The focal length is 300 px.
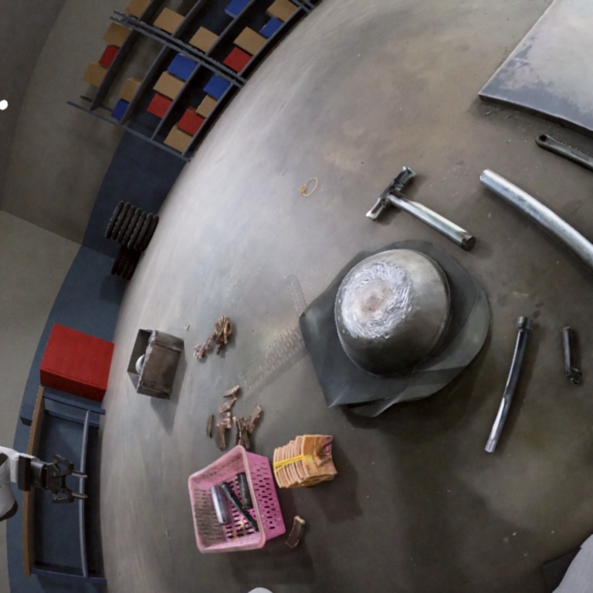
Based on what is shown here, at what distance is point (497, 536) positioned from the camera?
0.200m

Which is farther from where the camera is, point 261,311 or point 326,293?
point 261,311

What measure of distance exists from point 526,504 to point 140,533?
61.67 inches

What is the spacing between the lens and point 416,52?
60.5 centimetres

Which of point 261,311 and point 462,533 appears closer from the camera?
point 462,533

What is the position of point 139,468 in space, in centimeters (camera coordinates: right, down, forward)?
(-79.1, 86.5, 117.3)

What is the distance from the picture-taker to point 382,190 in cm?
54.9

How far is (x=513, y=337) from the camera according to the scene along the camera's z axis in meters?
0.285

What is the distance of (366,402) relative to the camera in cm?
39.8

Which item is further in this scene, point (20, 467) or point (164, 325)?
point (164, 325)

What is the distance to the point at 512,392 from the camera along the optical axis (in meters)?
0.257

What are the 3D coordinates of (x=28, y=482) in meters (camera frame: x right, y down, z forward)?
(-0.654, 0.454, 0.407)

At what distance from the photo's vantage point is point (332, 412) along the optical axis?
0.462m

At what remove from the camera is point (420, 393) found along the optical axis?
1.080 ft

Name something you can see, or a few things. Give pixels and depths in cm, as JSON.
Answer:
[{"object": "round grey metal dome", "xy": [379, 324], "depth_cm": 38.2}, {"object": "pink plastic basket", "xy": [196, 480], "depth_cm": 61.0}]

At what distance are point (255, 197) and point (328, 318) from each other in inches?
27.74

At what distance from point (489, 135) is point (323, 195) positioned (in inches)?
16.49

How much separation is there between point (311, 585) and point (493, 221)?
0.651 meters
